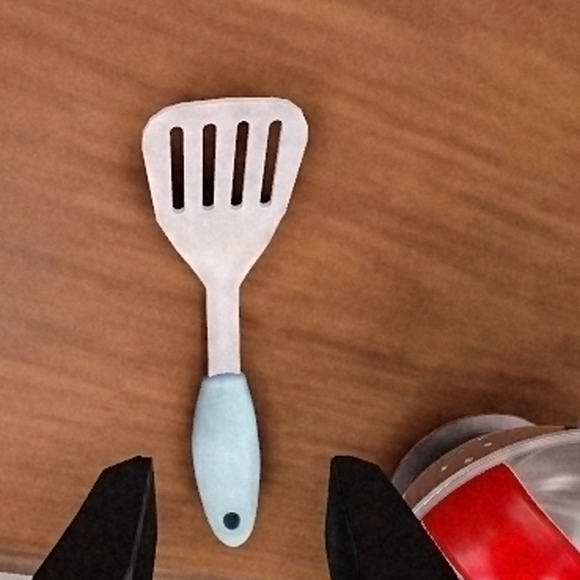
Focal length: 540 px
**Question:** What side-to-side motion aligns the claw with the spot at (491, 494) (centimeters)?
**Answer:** I need to move sideways to line up with the spot at (491, 494), and the move is 6.3cm right.

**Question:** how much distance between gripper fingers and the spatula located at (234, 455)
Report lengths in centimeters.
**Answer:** Distance from the claw tips to the spatula located at (234, 455) is estimated at 2.5cm.

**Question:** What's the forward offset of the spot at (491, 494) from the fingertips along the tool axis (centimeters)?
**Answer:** Only counting the approach direction, the spot at (491, 494) is forward of the fingertip plane by 1.1cm.

